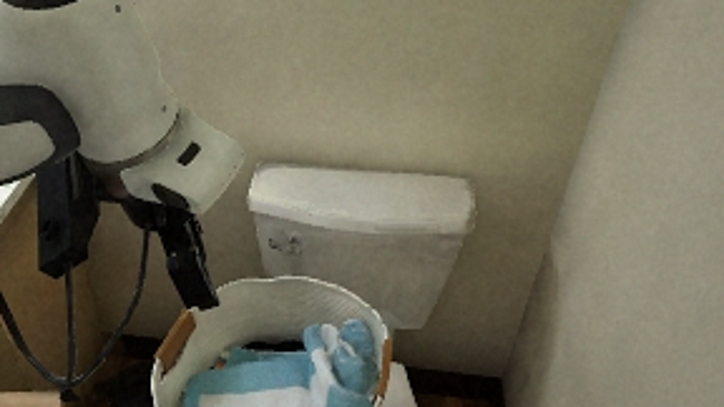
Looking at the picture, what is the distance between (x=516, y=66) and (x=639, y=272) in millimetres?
483

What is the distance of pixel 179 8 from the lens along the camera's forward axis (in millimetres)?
1349

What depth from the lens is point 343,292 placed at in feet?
4.073

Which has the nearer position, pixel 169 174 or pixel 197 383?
pixel 169 174

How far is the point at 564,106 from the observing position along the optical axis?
1.465m

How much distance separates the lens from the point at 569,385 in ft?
4.655

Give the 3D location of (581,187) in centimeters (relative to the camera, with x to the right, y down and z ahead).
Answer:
(43.8, -3.0, 148.1)

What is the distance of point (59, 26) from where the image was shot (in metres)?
0.385

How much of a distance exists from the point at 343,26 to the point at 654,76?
1.824ft

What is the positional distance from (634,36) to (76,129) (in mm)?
1103

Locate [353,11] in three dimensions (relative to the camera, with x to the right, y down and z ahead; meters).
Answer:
(-0.027, -0.375, 1.348)

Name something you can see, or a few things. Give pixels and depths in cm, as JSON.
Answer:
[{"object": "toilet tank lid", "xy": [428, 194], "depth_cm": 149.5}]

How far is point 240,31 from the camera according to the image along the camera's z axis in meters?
1.376

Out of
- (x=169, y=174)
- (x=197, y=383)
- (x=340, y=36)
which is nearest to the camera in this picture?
(x=169, y=174)

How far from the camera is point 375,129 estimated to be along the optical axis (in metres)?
1.509

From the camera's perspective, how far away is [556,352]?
1523 mm

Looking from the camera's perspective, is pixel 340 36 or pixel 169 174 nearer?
pixel 169 174

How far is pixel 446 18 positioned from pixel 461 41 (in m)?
0.057
